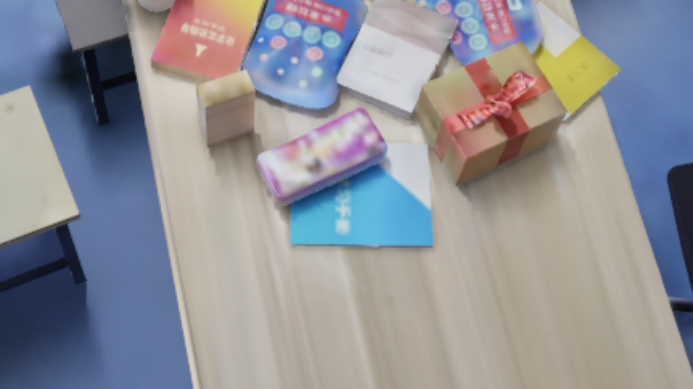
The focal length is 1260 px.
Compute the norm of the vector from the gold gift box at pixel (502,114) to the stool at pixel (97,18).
1.00 m
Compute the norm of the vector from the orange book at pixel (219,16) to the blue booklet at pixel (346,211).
0.44 m
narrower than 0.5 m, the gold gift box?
Yes
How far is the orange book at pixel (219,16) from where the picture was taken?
2.31 m
